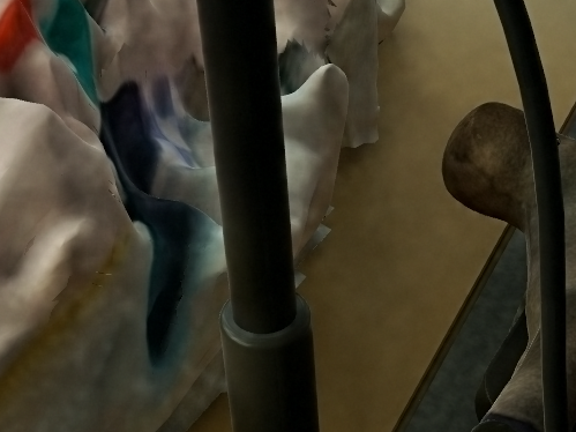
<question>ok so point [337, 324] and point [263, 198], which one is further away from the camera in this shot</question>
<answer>point [337, 324]</answer>
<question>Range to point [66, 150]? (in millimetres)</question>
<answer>439</answer>
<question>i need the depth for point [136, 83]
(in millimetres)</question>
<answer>524</answer>
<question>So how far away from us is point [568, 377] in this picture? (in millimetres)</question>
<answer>479</answer>
